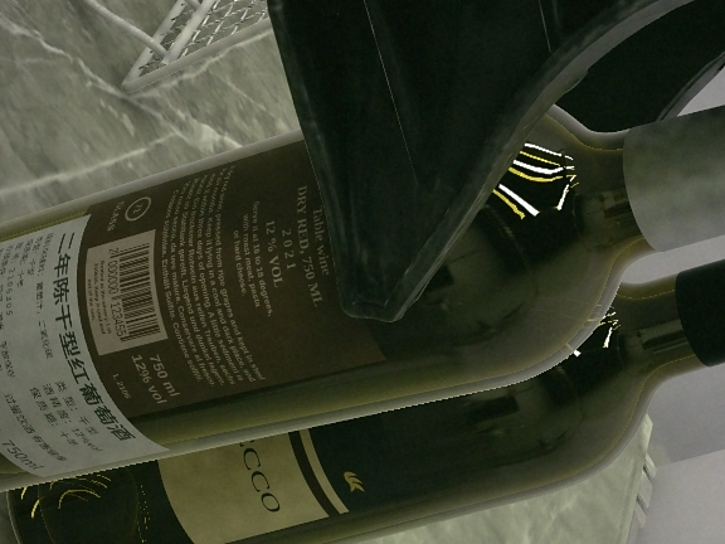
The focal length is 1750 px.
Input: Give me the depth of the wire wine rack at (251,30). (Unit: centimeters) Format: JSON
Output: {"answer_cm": 67.5}
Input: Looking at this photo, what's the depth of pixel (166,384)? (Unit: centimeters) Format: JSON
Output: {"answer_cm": 43.5}
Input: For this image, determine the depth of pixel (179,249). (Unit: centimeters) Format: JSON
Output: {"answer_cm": 42.7}
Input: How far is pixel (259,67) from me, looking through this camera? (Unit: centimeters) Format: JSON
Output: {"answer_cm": 81.5}
